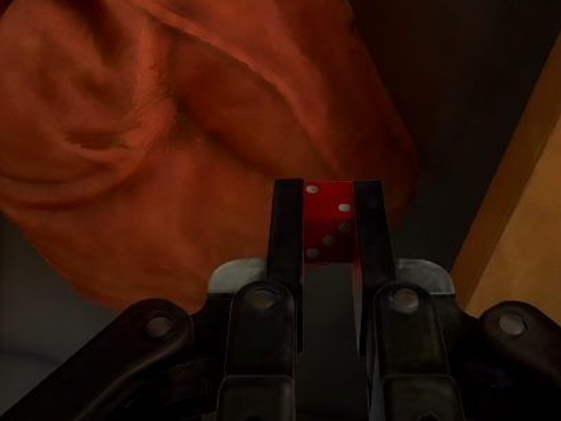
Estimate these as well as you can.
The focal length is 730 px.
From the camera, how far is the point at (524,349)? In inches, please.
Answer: 4.9
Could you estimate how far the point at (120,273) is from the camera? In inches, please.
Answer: 15.4
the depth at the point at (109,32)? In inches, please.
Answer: 11.1
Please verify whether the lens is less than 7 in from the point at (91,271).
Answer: No.
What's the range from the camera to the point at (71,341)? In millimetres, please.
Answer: 619
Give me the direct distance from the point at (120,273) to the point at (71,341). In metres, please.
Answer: 0.256
